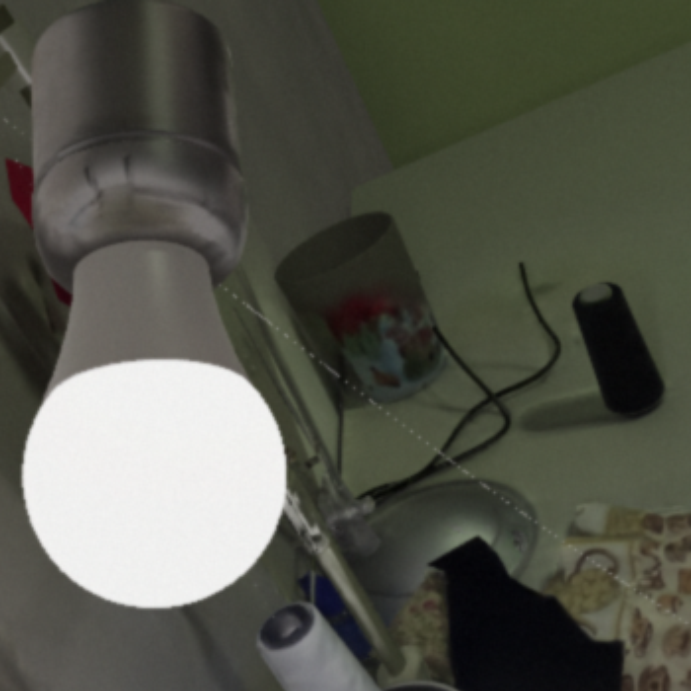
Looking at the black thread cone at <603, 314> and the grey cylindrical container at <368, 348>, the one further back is the grey cylindrical container.
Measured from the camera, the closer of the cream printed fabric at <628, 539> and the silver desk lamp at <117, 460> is the silver desk lamp.
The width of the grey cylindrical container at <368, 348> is 13cm.
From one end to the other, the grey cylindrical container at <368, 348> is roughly 22cm.
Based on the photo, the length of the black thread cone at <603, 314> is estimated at 13cm.
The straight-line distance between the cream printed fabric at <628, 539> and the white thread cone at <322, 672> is 37cm.
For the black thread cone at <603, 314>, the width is 5cm.
